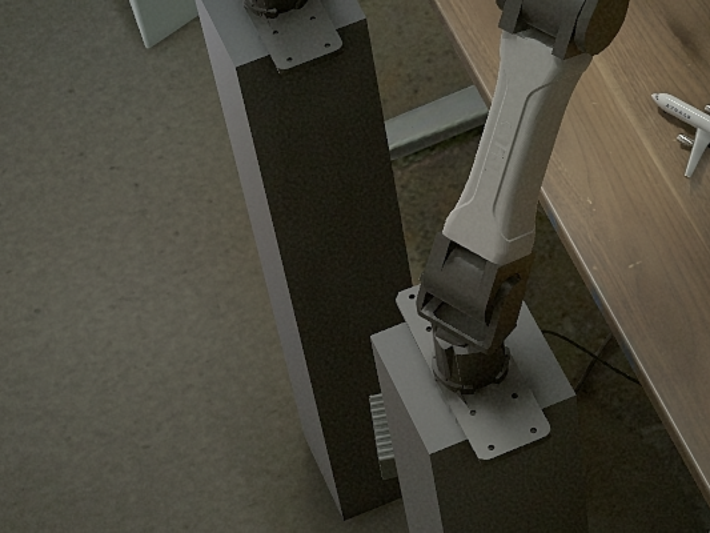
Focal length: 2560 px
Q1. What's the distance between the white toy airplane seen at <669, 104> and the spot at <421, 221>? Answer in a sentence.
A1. I'd say 1.11 meters.

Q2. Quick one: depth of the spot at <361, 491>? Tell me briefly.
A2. Around 3.17 meters.

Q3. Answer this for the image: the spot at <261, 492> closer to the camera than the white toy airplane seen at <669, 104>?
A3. no

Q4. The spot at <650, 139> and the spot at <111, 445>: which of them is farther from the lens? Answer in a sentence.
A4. My answer is the spot at <111, 445>.

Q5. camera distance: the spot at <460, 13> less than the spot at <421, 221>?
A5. yes

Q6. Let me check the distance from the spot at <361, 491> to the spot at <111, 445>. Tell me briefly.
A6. Roughly 0.36 meters in a straight line.

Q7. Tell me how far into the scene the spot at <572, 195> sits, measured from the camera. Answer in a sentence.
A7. The camera is 2.37 meters from the spot at <572, 195>.

